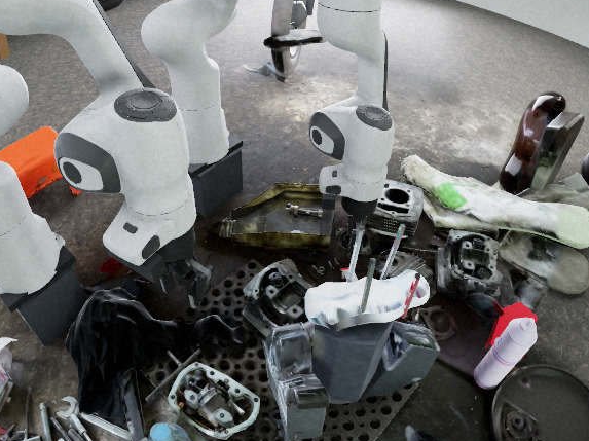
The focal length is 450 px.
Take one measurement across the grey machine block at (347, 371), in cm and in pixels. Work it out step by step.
True span: about 26.6 cm
Edges: (270, 386), (437, 354)
Span in pixels = sqrt((437 - 270)^2 + (386 - 354)^2) = 170 px
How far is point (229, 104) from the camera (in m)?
1.47
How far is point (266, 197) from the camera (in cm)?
108.7
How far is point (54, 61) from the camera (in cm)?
164.1
